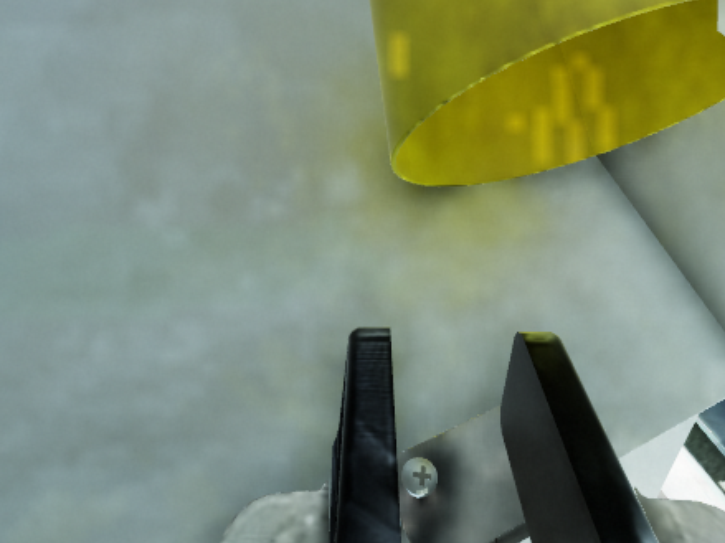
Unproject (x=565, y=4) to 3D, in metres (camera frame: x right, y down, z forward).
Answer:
(0.027, -0.036, 0.068)

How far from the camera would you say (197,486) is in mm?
97

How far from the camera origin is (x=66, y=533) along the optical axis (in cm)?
9.1

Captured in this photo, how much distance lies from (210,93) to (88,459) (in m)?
0.09

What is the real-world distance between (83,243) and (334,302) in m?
0.06

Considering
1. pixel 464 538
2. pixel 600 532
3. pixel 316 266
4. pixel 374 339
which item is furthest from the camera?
pixel 316 266

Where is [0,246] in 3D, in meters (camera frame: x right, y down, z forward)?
(-0.075, -0.005, 0.111)

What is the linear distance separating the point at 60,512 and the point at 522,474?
0.08 meters

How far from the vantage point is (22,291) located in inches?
4.23

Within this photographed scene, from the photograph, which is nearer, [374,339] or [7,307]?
[374,339]

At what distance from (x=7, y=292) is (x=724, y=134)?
0.510ft

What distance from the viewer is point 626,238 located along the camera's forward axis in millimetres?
138

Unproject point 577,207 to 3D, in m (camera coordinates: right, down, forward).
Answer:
(0.058, -0.018, 0.140)

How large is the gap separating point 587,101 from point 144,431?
5.06 inches

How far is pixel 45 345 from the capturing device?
0.10 metres

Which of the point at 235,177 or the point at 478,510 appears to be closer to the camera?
the point at 478,510

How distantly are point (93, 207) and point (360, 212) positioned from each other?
0.06 meters

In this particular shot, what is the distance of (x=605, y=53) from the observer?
130 millimetres

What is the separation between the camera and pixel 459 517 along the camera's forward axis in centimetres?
10.1

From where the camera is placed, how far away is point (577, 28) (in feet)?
0.22

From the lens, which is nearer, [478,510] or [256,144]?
[478,510]

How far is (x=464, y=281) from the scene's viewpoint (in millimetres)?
125

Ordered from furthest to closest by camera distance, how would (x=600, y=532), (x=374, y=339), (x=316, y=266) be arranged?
(x=316, y=266) > (x=374, y=339) > (x=600, y=532)
